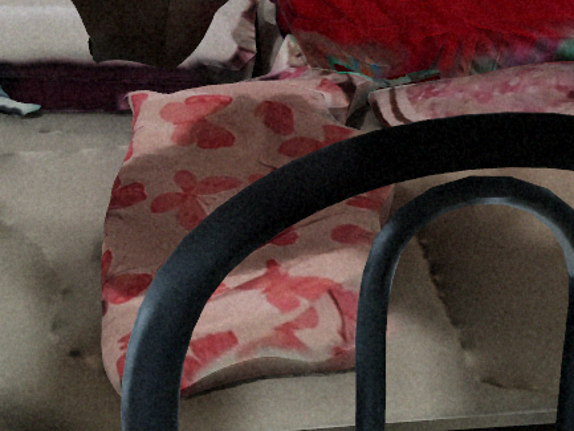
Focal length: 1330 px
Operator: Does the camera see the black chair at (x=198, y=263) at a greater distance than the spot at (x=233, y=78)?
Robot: no
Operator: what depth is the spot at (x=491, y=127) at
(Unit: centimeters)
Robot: 59.4
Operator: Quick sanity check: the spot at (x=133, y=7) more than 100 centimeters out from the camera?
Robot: no
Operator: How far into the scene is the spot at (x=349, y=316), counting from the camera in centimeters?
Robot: 75.3
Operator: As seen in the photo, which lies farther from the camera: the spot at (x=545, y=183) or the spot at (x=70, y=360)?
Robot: spot at (x=545, y=183)
